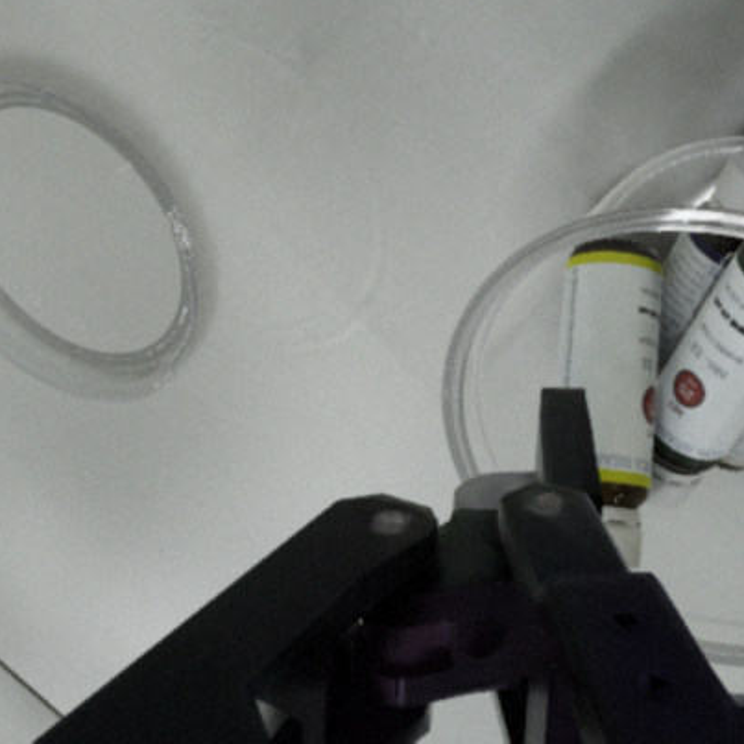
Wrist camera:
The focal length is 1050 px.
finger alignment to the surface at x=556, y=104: left: 0.6 inches and up: 1.6 inches
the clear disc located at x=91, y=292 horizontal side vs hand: left
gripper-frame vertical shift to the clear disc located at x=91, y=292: down: 1.4 inches
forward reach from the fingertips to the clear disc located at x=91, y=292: 7.8 inches
